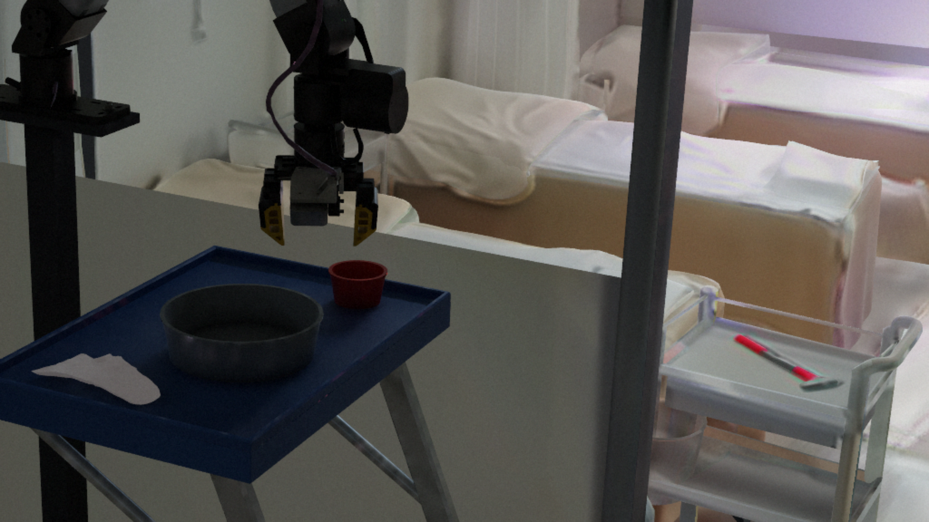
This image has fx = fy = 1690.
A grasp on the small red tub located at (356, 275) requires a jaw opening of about 6 centimetres.
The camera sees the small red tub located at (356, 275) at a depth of 208 centimetres.
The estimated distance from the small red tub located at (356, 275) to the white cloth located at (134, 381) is 38 centimetres.
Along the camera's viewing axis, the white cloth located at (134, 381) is 178 centimetres out.
